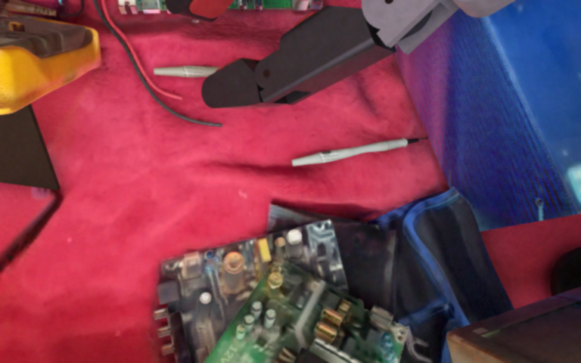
distance from camera to the surface at 34,204? Measure in cm.
about 35.3 cm
What's the distance to the grey probe located at 190,72 from the camera position? Measure in cm.
about 39.0 cm
Find the distance between the surface at 209,172 and the camera. Measure in cm.
about 37.9 cm
Tell me the distance between the camera and the surface at 414,234. Measure in cm.
about 38.9 cm
Out of the surface at 539,158 and the surface at 172,84, which one is the farther away?
the surface at 172,84
What's the camera's distance to the surface at 513,280? Measure in cm.
about 41.6 cm
Give the depth of the surface at 254,44 relative to the camera. Measure in cm.
about 40.5 cm
